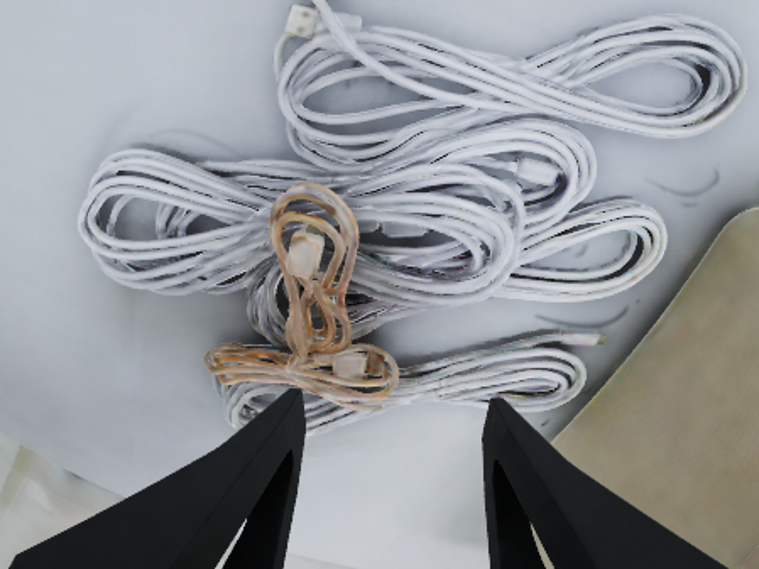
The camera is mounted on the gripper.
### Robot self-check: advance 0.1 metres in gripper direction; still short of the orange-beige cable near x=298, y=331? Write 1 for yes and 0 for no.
0

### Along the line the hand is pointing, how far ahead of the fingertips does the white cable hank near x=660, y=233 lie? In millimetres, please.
The white cable hank near x=660, y=233: 86 millimetres.

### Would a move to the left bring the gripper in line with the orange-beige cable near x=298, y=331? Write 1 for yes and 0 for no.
1

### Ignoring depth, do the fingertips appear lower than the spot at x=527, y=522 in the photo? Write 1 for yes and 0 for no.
0.

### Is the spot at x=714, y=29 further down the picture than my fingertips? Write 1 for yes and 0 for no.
0.

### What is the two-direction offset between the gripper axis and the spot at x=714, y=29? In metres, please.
Aligning the claw with the spot at x=714, y=29 in the gripper's own frame takes 0.123 metres to the right and 0.105 metres up.

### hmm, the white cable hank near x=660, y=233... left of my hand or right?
Looks like right.

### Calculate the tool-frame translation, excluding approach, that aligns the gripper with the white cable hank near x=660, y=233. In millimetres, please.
You'd move 112 millimetres to the right and 15 millimetres up.

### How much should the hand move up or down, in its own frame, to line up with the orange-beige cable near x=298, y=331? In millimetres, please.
Go 24 millimetres down.

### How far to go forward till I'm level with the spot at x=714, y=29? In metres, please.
0.084 metres more.

